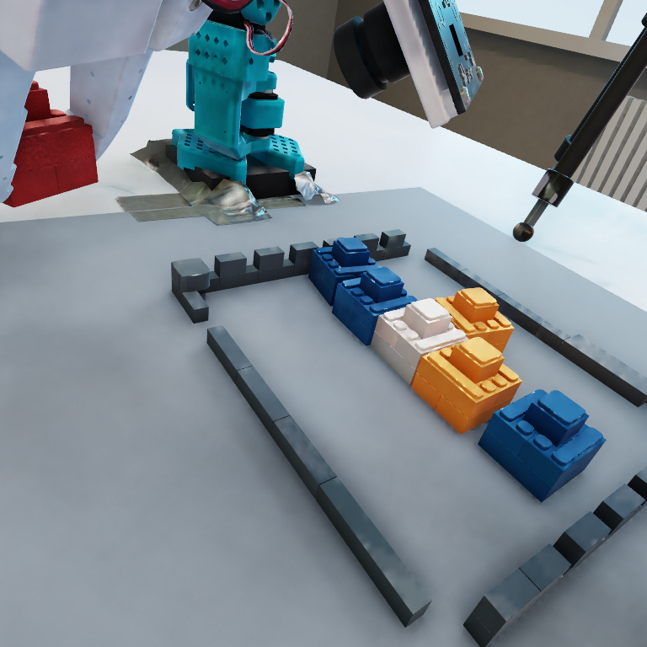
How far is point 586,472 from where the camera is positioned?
201 millimetres

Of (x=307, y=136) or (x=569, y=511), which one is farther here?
(x=307, y=136)

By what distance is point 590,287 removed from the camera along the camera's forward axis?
0.35 metres

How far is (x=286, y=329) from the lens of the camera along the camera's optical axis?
248 mm

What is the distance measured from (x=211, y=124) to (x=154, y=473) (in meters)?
0.26

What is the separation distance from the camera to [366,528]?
0.15m

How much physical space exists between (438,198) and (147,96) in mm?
400

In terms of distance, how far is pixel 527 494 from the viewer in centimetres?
18.7

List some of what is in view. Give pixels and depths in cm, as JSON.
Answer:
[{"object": "orange toy brick", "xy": [473, 387], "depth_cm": 19.9}, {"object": "blue toy brick", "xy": [539, 425], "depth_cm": 18.5}, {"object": "white toy brick", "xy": [409, 324], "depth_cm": 23.1}]

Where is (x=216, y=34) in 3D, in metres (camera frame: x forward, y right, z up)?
(0.305, -0.067, 0.183)

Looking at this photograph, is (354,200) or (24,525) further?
(354,200)

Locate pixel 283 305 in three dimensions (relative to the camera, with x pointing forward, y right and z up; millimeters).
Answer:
(266, -22, 10)

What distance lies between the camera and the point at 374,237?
1.035ft

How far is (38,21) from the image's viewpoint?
0.07 m

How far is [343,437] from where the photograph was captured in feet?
0.64

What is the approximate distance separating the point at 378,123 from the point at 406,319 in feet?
1.81

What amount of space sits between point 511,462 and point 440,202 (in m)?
0.31

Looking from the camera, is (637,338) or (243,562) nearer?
(243,562)
